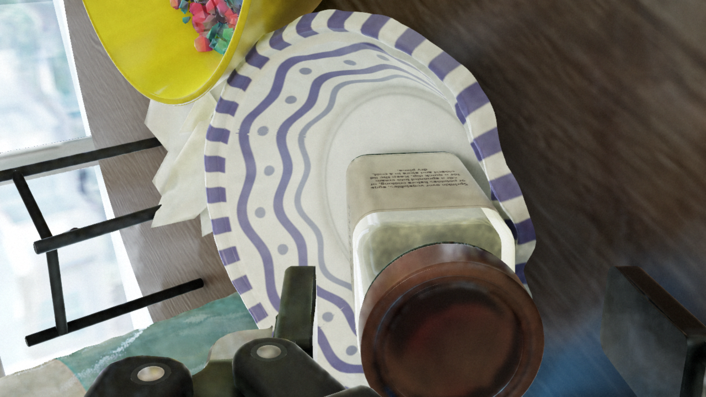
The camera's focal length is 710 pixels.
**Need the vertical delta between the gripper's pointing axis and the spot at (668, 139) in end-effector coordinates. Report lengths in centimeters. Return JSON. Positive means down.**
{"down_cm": -2.9}

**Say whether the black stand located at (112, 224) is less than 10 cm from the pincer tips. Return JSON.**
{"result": false}

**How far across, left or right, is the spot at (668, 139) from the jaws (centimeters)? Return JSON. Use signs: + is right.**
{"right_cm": 6.6}

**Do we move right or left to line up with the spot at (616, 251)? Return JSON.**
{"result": "right"}

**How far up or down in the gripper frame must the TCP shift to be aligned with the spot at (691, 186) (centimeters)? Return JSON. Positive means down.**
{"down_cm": -1.7}

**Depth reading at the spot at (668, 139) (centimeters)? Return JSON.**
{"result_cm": 20.1}

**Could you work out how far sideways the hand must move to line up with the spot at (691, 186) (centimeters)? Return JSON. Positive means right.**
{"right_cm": 7.1}

